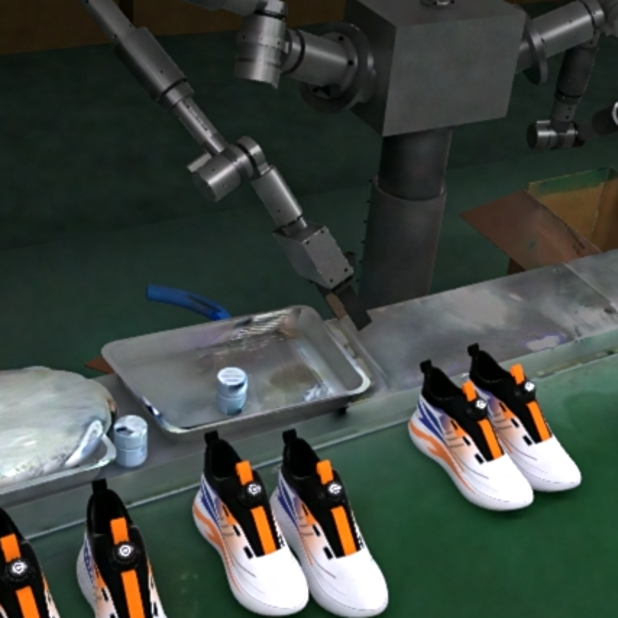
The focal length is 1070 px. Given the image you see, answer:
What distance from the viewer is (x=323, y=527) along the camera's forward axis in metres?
1.485

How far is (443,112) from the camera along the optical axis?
80.11 inches

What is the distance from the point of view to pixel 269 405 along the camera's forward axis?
1761 mm

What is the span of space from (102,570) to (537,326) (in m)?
0.990

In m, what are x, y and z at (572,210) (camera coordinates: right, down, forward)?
(0.778, -0.291, 3.125)

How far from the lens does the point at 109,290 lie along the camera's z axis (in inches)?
129.57

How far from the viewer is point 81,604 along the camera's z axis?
1466 millimetres

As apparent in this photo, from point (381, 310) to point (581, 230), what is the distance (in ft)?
4.551

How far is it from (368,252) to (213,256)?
1.295 meters

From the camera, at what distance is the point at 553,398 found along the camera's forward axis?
1911 mm

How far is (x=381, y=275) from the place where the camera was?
2.269 meters

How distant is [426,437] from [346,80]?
0.651 m

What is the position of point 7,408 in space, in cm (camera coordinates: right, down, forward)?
(-44.2, 14.6, 160.7)

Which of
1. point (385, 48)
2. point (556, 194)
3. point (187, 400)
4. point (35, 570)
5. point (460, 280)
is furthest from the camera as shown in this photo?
point (460, 280)

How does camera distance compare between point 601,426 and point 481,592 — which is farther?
point 601,426

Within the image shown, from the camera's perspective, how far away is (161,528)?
1587mm

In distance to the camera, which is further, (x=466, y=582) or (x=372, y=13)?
(x=372, y=13)

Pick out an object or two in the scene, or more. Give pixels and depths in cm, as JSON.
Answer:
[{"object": "steel tray", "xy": [284, 372], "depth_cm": 183.5}]
